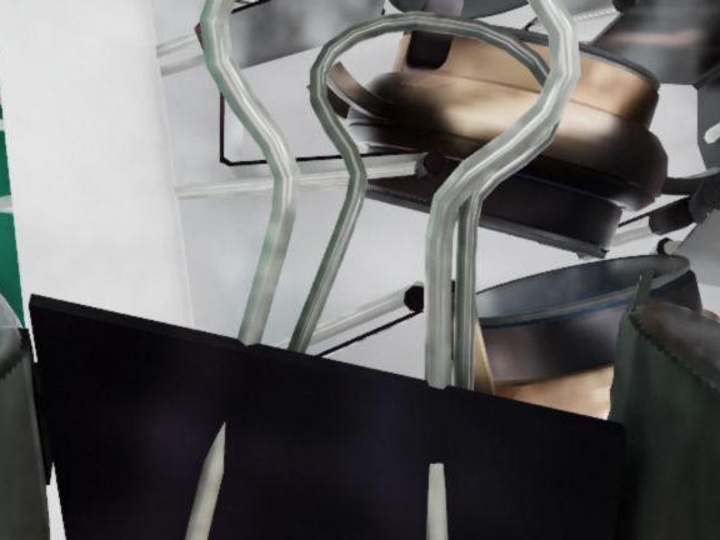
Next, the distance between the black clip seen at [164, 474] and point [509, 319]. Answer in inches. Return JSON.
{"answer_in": 2.3}

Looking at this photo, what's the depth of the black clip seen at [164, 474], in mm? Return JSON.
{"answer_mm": 79}

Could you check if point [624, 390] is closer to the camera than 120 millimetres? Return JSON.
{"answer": true}

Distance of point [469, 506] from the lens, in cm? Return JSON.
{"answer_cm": 7.6}

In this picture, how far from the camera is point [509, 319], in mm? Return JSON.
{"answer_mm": 128}

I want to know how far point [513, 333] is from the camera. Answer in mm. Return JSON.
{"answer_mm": 128}

